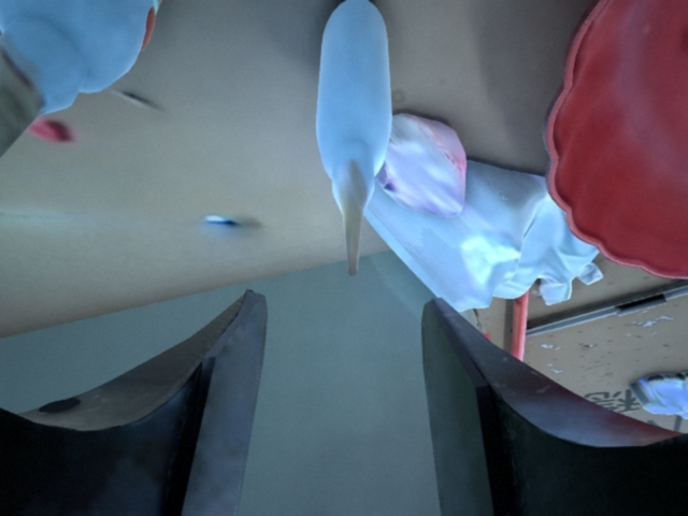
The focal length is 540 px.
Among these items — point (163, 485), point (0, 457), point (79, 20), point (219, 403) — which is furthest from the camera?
point (79, 20)

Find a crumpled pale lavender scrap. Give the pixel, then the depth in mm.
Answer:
(414, 166), 241 mm

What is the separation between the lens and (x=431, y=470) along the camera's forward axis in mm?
247

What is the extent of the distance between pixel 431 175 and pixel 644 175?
0.09 m

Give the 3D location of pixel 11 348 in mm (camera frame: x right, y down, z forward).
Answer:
(-249, 68, 404)

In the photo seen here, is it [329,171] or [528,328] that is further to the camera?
[528,328]

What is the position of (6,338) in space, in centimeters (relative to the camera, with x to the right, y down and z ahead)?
(-25.7, 6.1, 41.2)

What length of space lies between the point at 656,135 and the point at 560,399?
0.632 feet

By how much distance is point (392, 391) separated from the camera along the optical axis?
27.3 cm

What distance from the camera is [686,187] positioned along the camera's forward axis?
247mm

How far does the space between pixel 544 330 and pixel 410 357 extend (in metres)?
0.14

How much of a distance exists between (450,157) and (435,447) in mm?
144

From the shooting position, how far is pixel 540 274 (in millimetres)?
305

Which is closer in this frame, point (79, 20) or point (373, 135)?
point (79, 20)

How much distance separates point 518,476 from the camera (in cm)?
7.7

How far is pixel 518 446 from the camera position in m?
0.08

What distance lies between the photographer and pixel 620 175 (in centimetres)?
23.2

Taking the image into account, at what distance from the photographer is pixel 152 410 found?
74 mm
